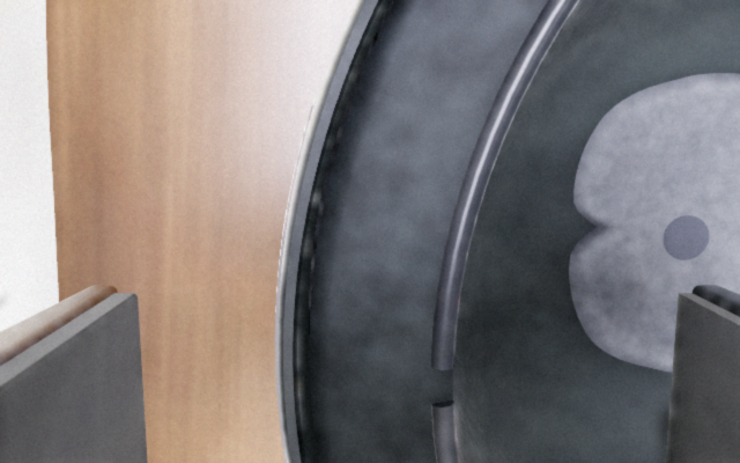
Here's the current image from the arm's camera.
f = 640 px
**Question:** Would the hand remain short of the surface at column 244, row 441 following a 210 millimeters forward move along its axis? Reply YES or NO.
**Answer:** NO

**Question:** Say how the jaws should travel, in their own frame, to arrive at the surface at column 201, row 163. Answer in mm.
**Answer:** left by 63 millimeters, then up by 26 millimeters, then forward by 131 millimeters

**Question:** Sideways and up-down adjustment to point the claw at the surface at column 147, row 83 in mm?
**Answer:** left by 81 millimeters, then up by 53 millimeters

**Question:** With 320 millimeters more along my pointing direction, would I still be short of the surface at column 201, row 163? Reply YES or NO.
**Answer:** NO

